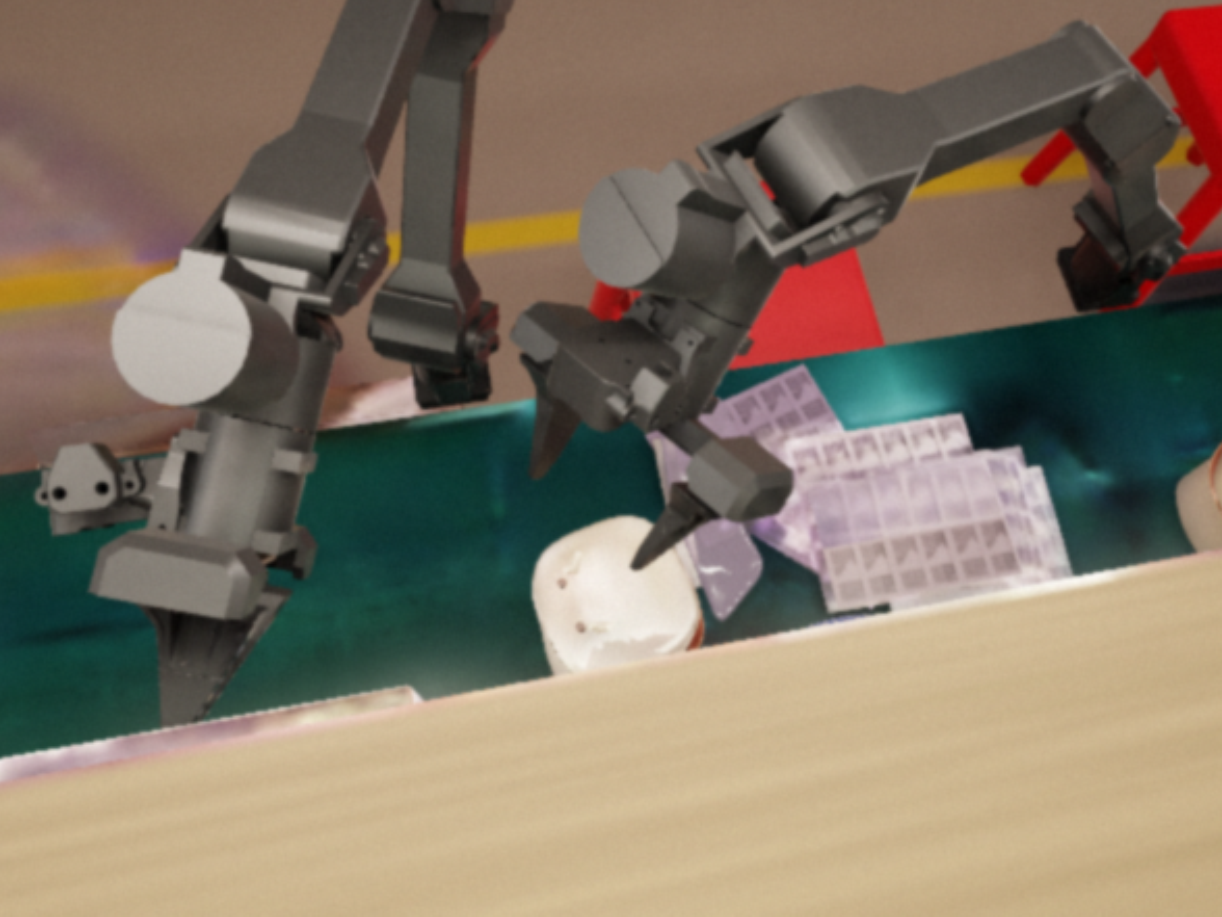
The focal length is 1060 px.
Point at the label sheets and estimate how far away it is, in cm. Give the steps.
Position in the image: (925, 510)
Edge pixels: (823, 547), (1003, 514)
Apparent span = √((1003 - 823)² + (547 - 514)²) = 183 px
Real span ≈ 16.4 cm
Distance = focal length · real span / apparent span = 1060 · 16.4 / 183 = 95.0 cm
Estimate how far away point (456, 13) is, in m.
0.686
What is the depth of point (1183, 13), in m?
1.608
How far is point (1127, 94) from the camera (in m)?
0.614
